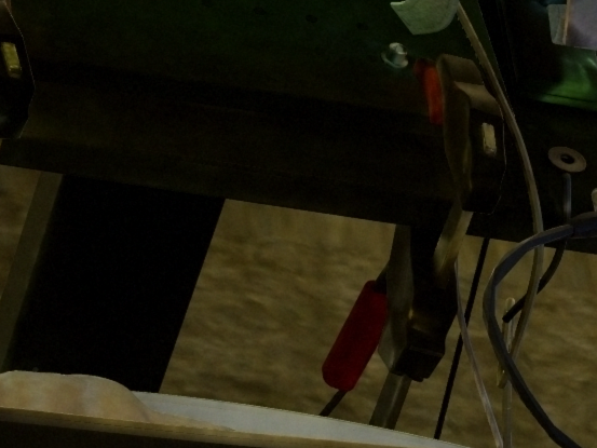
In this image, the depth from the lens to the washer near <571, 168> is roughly 1.90 metres.
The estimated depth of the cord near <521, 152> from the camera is 1.87 metres.
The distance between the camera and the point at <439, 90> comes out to 1.88 metres.
